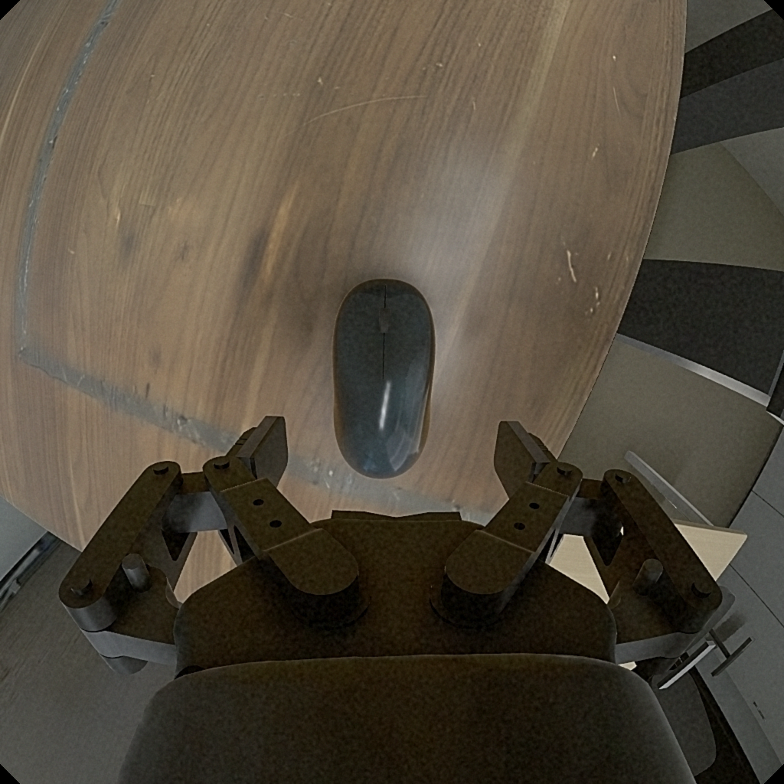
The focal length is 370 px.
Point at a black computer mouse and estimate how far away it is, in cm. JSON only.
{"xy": [376, 363], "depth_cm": 18.9}
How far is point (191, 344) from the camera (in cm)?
22.0
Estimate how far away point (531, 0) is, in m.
0.142
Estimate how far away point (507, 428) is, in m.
0.134
